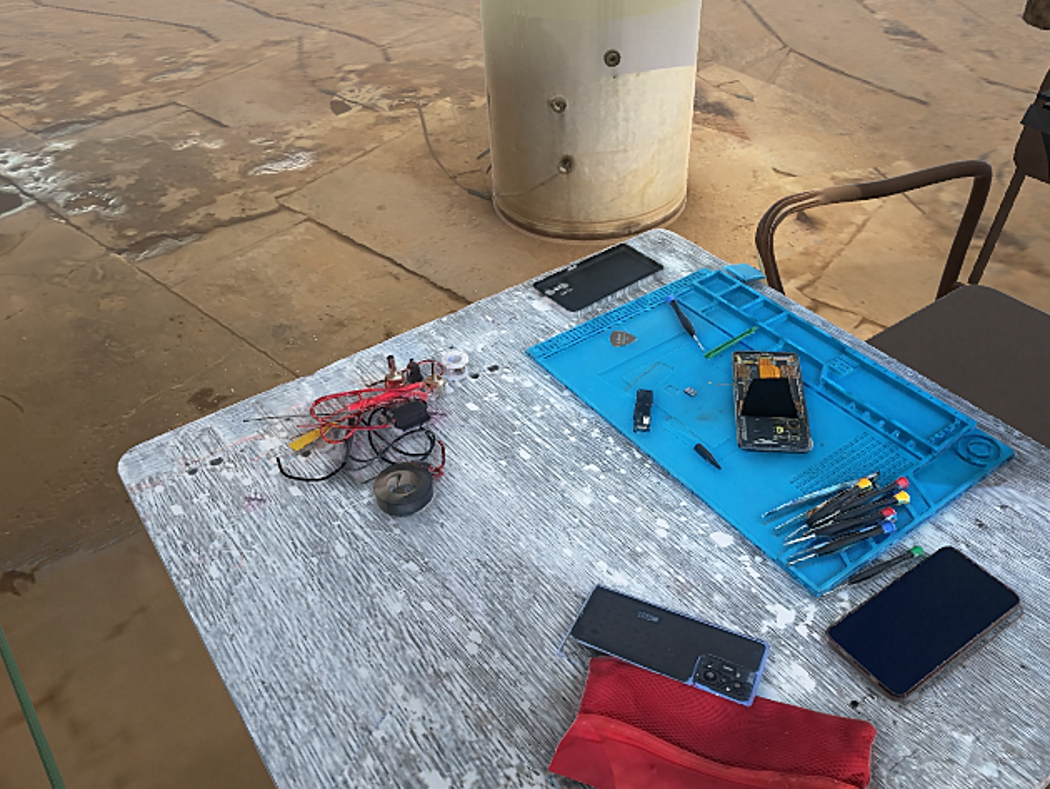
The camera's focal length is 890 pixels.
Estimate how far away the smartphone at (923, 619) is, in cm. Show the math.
True span ≈ 8.4 cm
Endpoints: (893, 582), (955, 660)
Span in pixels = √((955 − 893)² + (660 − 582)²) = 100 px
Distance from the camera = focal length × true span / span in pixels = 890 × 8.4 / 100 = 74.8 cm
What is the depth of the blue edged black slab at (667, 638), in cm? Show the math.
True span ≈ 16.1 cm
Endpoints: (583, 607), (761, 673)
Span in pixels = √((761 − 583)² + (673 − 607)²) = 190 px
Distance from the camera = focal length × true span / span in pixels = 890 × 16.1 / 190 = 75.4 cm
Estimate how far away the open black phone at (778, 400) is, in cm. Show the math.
True span ≈ 8.1 cm
Endpoints: (735, 407), (804, 396)
Span in pixels = √((804 − 735)² + (407 − 396)²) = 70 px
Distance from the camera = focal length × true span / span in pixels = 890 × 8.1 / 70 = 103.0 cm
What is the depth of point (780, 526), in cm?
86.0
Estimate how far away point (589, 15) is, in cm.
218.3
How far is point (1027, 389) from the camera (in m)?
1.371
